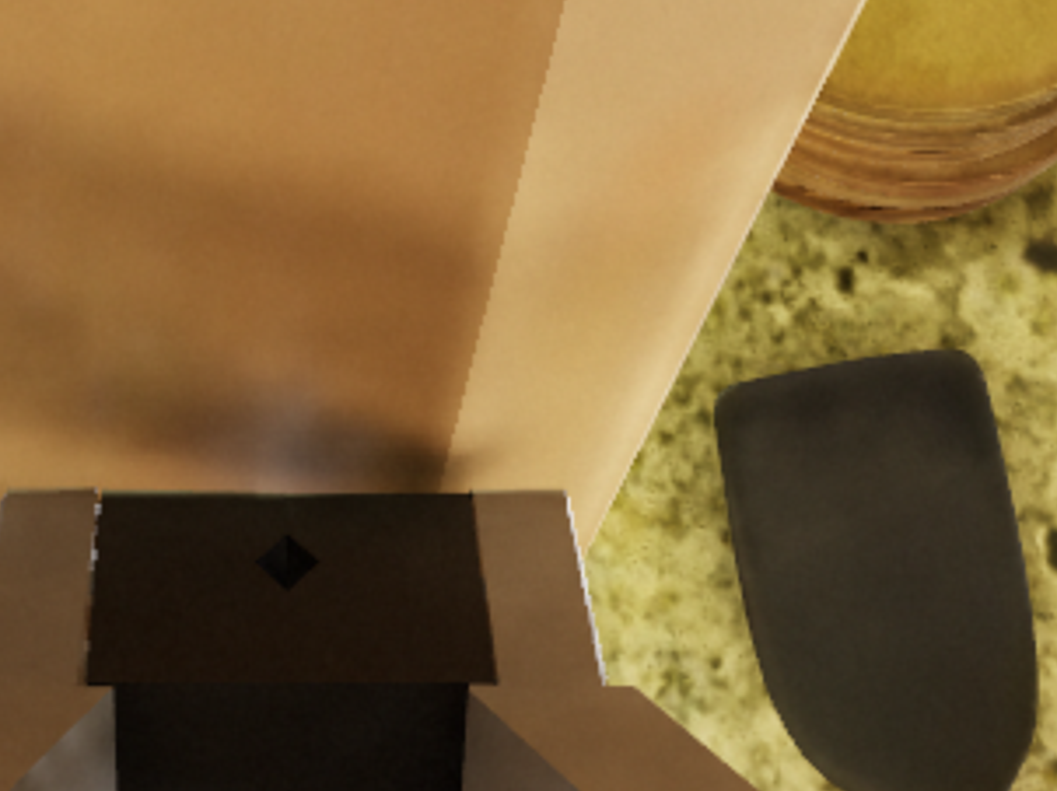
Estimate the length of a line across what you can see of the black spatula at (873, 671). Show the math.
True size ≈ 9.1 cm
Edge pixels: (766, 691), (1035, 642)
Size in the image = √((1035 − 766)² + (691 − 642)²) = 273 px
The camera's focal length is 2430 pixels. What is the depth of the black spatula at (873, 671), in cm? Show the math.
Depth = focal length × true size ÷ size in the image = 2430 × 9.1 ÷ 273 = 81.0 cm
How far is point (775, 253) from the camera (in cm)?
86.7
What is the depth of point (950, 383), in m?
0.82
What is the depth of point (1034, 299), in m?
0.86
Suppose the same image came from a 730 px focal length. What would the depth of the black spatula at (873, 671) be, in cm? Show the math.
Depth = focal length × true size ÷ size in the image = 730 × 9.1 ÷ 273 = 24.3 cm
